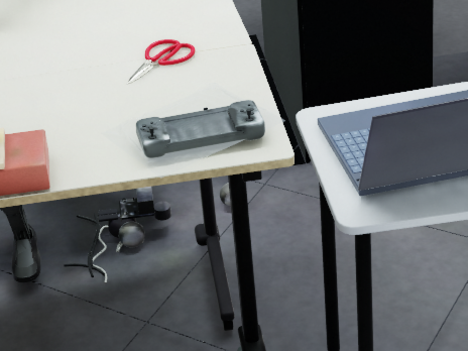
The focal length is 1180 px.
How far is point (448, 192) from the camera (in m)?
2.08
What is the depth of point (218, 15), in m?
2.42
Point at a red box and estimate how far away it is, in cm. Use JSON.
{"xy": [18, 172], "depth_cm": 194.6}
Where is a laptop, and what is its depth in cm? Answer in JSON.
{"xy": [438, 133], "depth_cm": 198.8}
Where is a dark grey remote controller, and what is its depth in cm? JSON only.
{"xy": [238, 118], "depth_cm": 200.6}
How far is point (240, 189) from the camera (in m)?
2.33
